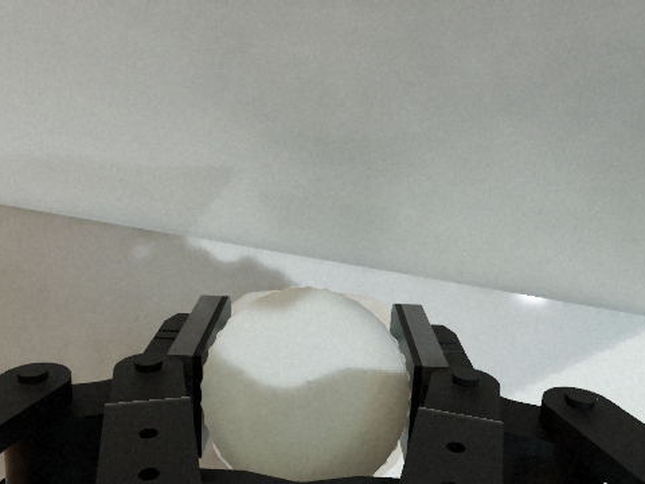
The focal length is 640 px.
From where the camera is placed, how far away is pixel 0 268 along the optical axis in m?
0.33

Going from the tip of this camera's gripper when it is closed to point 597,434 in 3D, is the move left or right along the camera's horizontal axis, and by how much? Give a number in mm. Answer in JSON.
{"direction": "right", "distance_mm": 45}

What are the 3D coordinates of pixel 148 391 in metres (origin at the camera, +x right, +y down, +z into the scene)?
(-0.029, 0.025, 0.105)

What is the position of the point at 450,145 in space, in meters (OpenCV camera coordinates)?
(0.030, -0.023, 0.153)

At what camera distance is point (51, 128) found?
0.632ft

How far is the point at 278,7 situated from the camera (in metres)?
0.11

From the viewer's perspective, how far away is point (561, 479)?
0.350 ft

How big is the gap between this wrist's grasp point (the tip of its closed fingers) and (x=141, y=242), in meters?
0.20

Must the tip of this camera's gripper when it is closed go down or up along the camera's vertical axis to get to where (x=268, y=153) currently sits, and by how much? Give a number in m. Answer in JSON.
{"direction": "up", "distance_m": 0.050}

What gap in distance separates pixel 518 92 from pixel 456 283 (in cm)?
21.3

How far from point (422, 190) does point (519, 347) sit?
163 millimetres

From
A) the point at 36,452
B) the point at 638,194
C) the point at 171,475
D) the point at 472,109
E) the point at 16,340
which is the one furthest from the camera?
the point at 16,340

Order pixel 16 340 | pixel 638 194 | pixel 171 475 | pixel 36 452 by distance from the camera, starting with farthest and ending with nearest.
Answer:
pixel 16 340, pixel 638 194, pixel 36 452, pixel 171 475

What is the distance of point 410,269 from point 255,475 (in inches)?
9.10

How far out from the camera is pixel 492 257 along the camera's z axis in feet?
0.85

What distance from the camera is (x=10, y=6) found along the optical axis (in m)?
0.12

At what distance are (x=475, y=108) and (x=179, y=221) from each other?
19.1cm

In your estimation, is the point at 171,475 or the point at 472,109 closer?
the point at 171,475

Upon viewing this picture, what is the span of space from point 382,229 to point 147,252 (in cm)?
14.1

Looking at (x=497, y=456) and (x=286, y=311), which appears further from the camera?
(x=286, y=311)

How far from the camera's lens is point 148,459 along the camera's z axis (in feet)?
0.26

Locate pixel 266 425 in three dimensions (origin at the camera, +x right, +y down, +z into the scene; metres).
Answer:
(-0.010, 0.034, 0.119)

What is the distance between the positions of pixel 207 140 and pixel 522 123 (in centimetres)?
8.6

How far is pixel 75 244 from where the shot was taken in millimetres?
328

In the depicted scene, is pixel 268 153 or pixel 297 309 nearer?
pixel 297 309

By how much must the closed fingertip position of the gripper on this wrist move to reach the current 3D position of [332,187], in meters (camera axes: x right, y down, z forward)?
(0.006, -0.042, 0.048)

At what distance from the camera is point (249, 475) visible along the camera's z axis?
8.8 centimetres
